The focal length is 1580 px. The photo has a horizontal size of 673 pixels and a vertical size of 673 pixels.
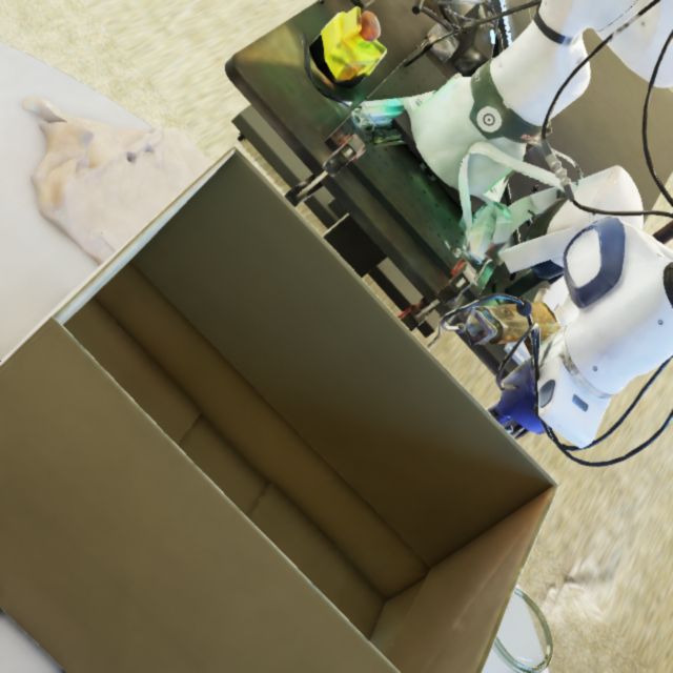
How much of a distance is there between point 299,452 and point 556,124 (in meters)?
1.148

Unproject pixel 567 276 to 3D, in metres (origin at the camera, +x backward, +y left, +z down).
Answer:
(-1.633, -0.239, -0.063)

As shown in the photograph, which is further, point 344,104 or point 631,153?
point 631,153

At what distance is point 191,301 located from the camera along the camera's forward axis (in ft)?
5.147

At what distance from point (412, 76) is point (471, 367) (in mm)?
1231

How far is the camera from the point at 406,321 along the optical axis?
2062mm

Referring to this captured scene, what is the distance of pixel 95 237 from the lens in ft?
5.520

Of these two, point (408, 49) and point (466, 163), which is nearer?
point (466, 163)

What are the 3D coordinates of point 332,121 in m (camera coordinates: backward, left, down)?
(-2.119, 0.005, -0.289)

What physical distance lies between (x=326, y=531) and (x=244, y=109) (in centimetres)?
174.5

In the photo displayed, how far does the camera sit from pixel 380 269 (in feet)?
10.783

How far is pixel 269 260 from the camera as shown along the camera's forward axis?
1521 mm

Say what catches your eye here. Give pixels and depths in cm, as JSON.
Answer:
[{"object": "yellow block", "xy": [334, 54], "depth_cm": 212.8}]

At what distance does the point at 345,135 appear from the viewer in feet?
6.878

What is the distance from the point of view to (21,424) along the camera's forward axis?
124.1 centimetres

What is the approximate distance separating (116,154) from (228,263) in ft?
0.990

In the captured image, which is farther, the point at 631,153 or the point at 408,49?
the point at 631,153

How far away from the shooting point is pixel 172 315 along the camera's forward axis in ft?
5.238
